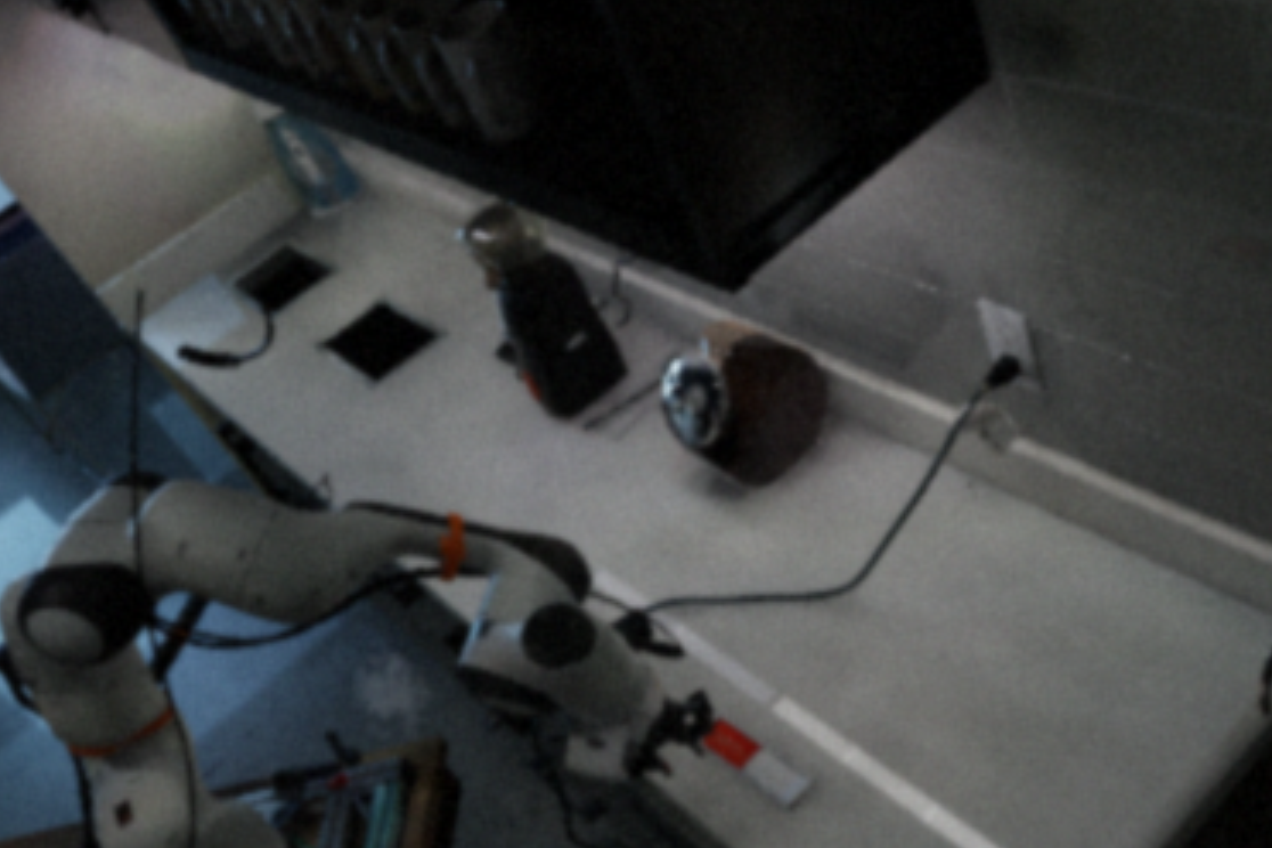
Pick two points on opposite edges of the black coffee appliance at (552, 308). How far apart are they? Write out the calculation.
Actual span ≈ 13.8 cm
Endpoints: (509, 333), (586, 290)
Span in the image = √((586 - 509)² + (333 - 290)²) = 88 px
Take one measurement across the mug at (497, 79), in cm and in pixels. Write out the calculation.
Actual span ≈ 14.2 cm
Endpoints: (461, 7), (526, 136)
Span in the image = √((526 - 461)² + (136 - 7)²) = 144 px
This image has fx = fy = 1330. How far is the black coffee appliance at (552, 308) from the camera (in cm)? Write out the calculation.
Depth = focal length · actual span / span in the image = 1330 · 13.8 / 88 = 208.6 cm
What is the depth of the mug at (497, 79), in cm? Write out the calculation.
Depth = focal length · actual span / span in the image = 1330 · 14.2 / 144 = 131.2 cm
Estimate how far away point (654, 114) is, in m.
1.025
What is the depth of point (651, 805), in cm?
165.2
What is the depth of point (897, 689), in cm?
158.3
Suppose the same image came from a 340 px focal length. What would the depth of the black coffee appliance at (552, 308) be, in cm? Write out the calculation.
Depth = focal length · actual span / span in the image = 340 · 13.8 / 88 = 53.3 cm
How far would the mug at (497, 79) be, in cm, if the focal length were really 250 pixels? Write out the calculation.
Depth = focal length · actual span / span in the image = 250 · 14.2 / 144 = 24.7 cm
